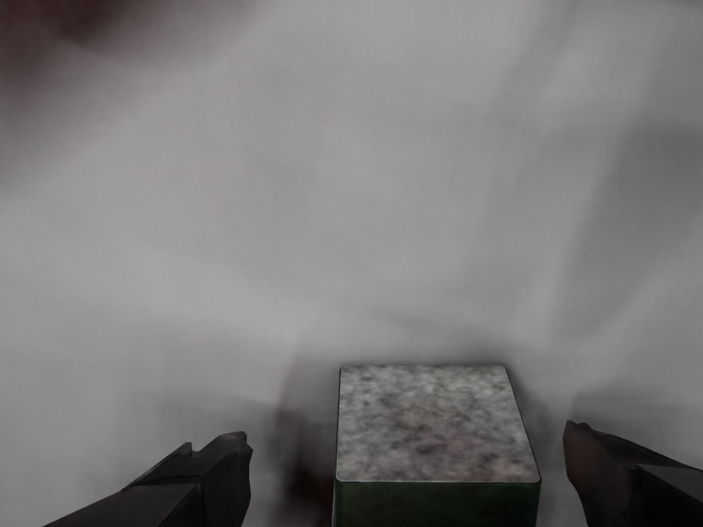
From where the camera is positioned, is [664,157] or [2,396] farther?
[2,396]

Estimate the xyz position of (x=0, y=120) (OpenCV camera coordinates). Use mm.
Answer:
(-68, -28, 142)

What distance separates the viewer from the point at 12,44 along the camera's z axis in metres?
0.136

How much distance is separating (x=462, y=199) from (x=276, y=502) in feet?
0.288

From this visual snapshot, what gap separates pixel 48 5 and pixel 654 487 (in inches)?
5.08

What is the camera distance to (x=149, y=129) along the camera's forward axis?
143mm

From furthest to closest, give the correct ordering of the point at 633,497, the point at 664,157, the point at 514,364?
the point at 514,364, the point at 664,157, the point at 633,497

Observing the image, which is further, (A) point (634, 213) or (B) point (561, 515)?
(B) point (561, 515)

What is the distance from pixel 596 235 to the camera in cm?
15.1

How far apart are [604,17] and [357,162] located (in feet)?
0.171

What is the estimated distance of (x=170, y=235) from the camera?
152 mm

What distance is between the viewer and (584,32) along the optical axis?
134 millimetres

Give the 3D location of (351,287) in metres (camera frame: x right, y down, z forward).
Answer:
(0.000, 0.005, 0.157)

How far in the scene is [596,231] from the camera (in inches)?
5.93

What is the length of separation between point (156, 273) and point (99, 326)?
19 mm

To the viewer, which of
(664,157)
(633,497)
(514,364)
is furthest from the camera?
(514,364)

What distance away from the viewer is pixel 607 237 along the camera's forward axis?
151mm

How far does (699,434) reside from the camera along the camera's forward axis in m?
0.171

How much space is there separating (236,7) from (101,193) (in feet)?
0.152

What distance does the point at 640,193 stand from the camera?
0.147 metres

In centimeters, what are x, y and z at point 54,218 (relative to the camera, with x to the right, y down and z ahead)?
(-6.1, -0.9, 15.1)

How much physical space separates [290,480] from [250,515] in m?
0.015
